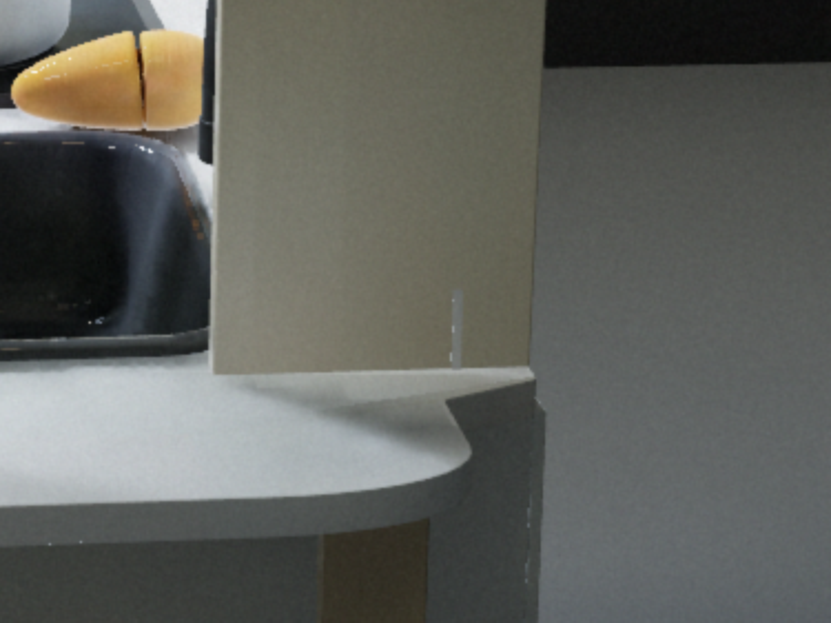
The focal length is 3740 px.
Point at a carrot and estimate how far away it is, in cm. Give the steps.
Pixel: (103, 98)
Edges: (77, 46), (77, 125)
Span in pixels = 125 - 46 = 79 px
True span ≈ 2.9 cm
Distance = focal length × true span / span in pixels = 3740 × 2.9 / 79 = 137.3 cm
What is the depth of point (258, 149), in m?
1.10
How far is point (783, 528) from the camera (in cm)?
250.7
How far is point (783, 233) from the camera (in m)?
3.16
